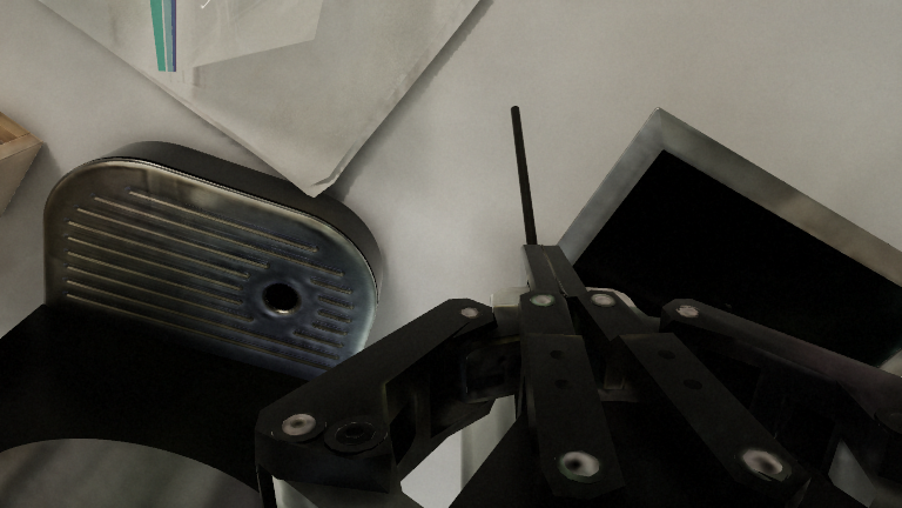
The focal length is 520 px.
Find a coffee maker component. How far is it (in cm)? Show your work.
Location: (305, 309)
Opposite edges: (43, 220), (375, 312)
Size in pixels = √((375 - 43)² + (312 - 220)²) = 345 px
Physical size ≈ 19.5 cm
Distance = focal length × physical size / size in pixels = 520 × 19.5 / 345 = 29.4 cm
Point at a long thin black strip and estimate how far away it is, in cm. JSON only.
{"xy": [524, 194], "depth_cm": 18.9}
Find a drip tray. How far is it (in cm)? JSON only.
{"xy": [237, 180], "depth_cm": 29.9}
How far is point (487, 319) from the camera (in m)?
0.12
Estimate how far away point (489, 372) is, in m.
0.12
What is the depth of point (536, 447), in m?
0.08
